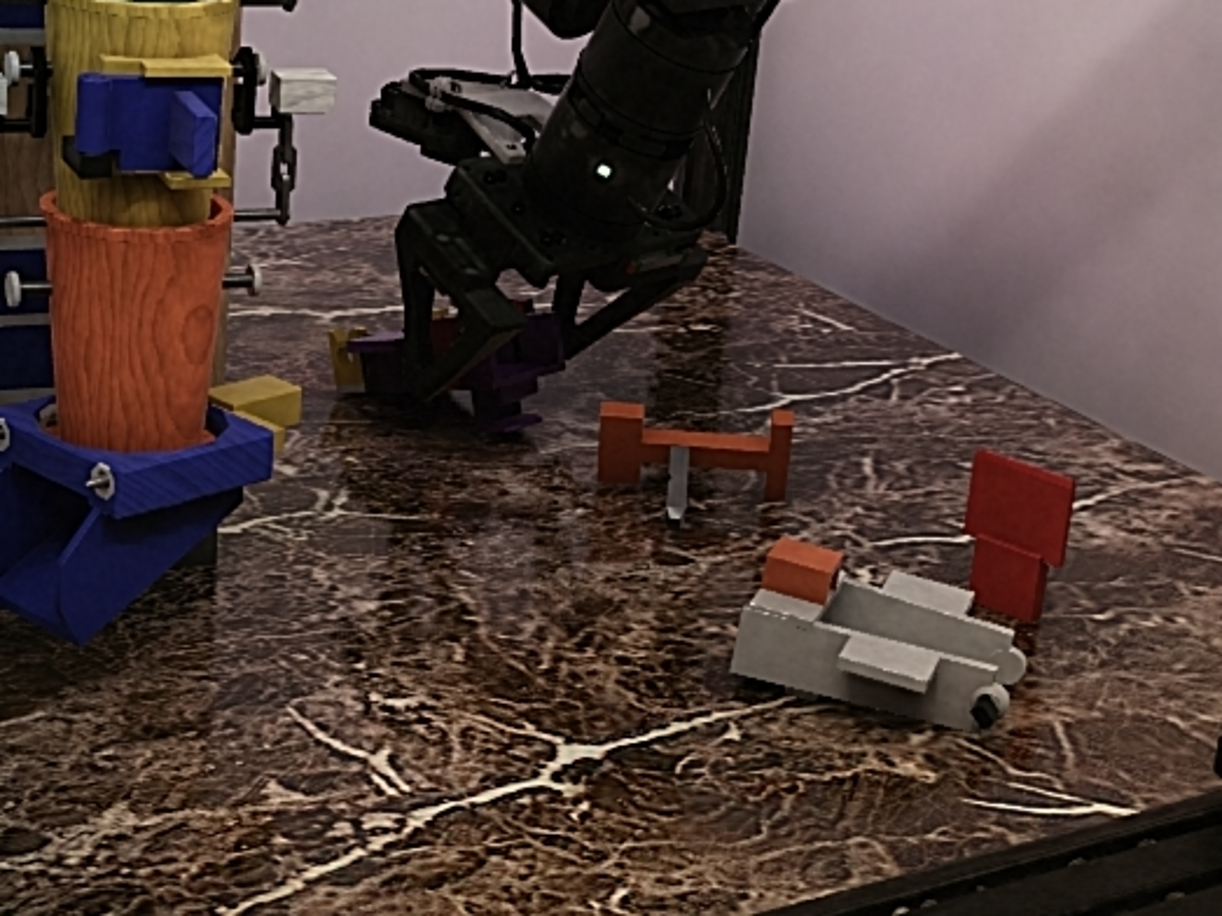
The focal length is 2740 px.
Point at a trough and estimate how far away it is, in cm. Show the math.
Location: (914, 669)
Endpoints: (745, 603), (1014, 683)
Size in pixels = √((1014 - 745)² + (683 - 603)²) = 281 px
True size ≈ 10.6 cm
Distance from the camera = focal length · true size / size in pixels = 2740 · 10.6 / 281 = 103.4 cm
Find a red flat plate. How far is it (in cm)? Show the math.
Location: (1010, 498)
Endpoints: (1001, 614), (1026, 463)
Size in pixels = √((1026 - 1001)² + (614 - 463)²) = 153 px
True size ≈ 6.2 cm
Distance from the camera = focal length · true size / size in pixels = 2740 · 6.2 / 153 = 111.0 cm
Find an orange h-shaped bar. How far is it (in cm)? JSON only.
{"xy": [697, 449], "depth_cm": 114.2}
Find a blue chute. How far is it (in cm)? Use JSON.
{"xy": [103, 533], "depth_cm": 88.2}
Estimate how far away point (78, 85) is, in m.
0.829
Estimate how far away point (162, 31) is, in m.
0.840
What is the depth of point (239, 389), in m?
0.949
